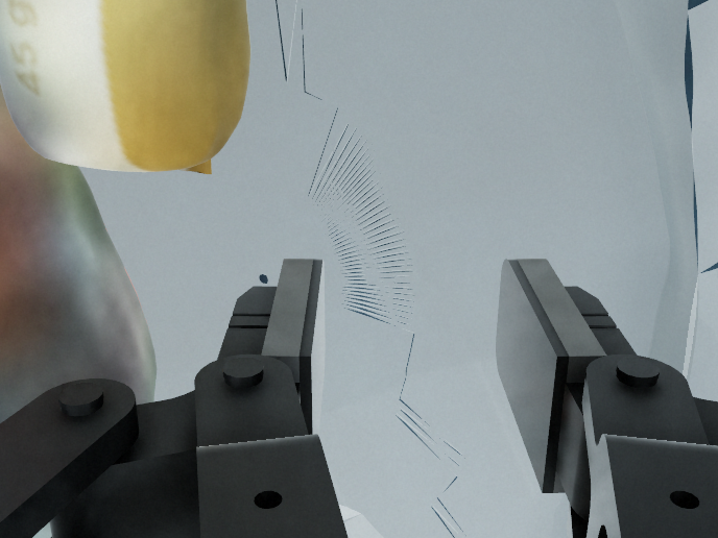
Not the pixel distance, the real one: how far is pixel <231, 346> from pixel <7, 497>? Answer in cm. I get 4.4 centimeters.
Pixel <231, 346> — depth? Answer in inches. Somewhere near 4.8 inches.
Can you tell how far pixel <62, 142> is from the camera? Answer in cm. It's about 14.0 centimeters away.
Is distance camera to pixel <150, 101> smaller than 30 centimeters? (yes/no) yes
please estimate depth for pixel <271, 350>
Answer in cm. It's roughly 11.2 centimeters from the lens.
